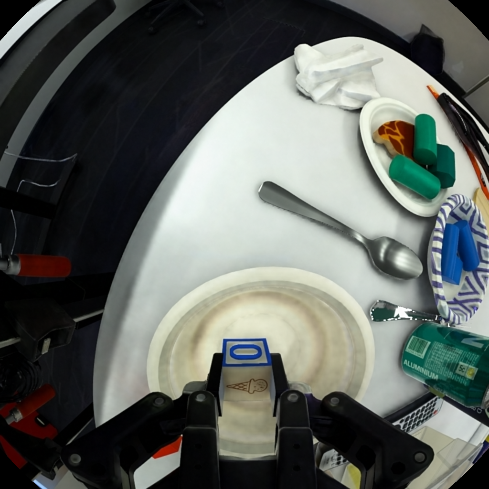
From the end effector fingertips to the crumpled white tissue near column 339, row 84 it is twenty-eight centimetres.
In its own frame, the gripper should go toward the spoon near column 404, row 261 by sixteen centimetres to the right and five centimetres up.
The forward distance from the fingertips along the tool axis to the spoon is six centimetres.
